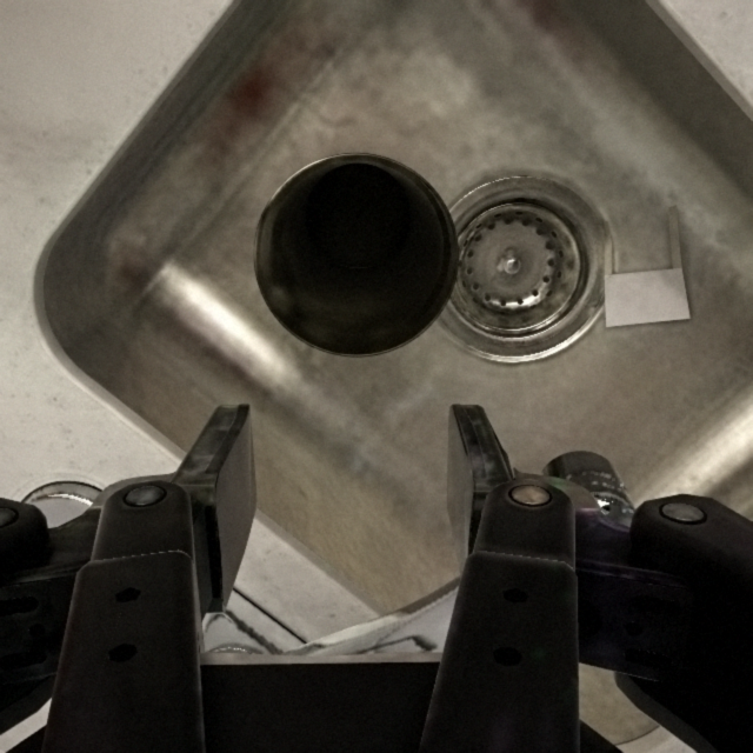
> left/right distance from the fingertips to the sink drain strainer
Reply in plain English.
Approximately 84 mm to the right.
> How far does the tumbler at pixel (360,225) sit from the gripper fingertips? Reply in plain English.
That's about 316 mm.
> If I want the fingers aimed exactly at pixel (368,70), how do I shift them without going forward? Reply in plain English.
Roughly 1 mm to the right and 90 mm up.
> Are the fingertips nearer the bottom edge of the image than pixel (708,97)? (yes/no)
Yes.
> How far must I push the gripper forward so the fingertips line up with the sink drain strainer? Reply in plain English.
Approximately 353 mm.
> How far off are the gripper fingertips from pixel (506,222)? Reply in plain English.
About 363 mm.
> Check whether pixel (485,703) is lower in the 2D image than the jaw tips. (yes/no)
Yes.
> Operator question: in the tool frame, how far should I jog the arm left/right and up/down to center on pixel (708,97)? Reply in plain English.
The alignment correction needed for pixel (708,97) in the gripper's own frame is 153 mm to the right and 72 mm up.
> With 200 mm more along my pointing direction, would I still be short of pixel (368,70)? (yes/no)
Yes
